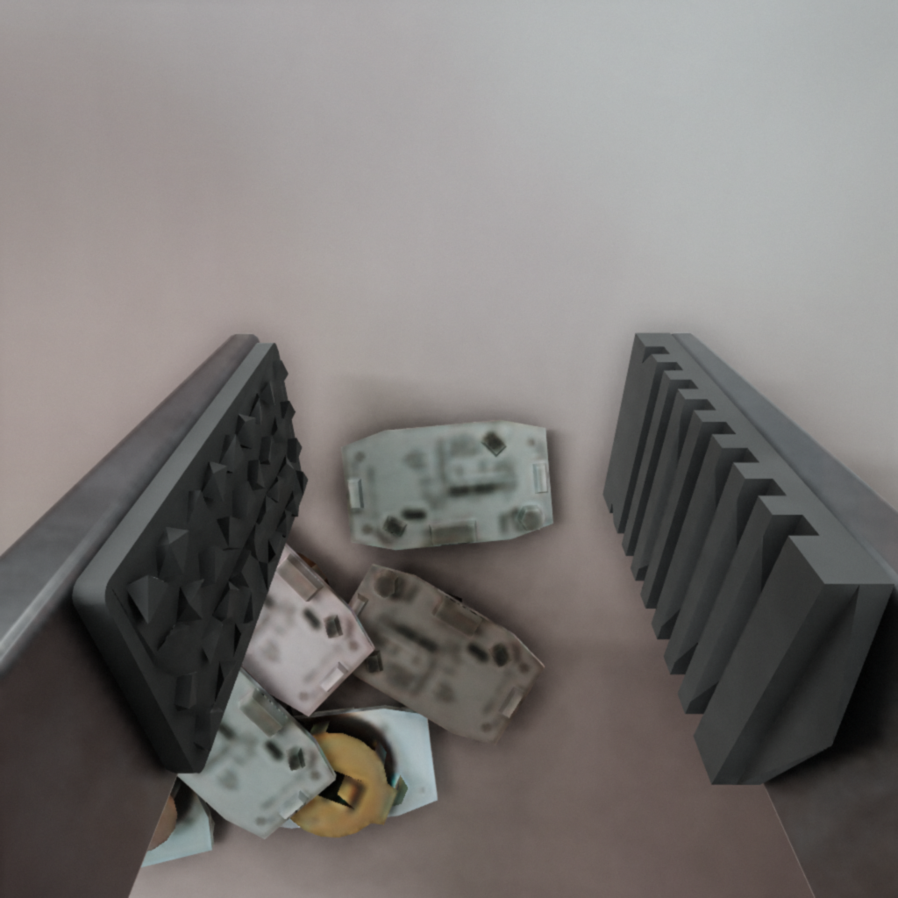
Measured against the claw, the surface at (221, 47) lies left.
For the fingertips to be even with the surface at (399, 134), the arm must advance 3.5 cm.
Relative to the jaws, the side-to-side position of the surface at (517, 203) is 0.9 cm to the right.
Seen from the wrist camera, the surface at (399, 134) is offset from the fingertips by 0.9 cm to the left.
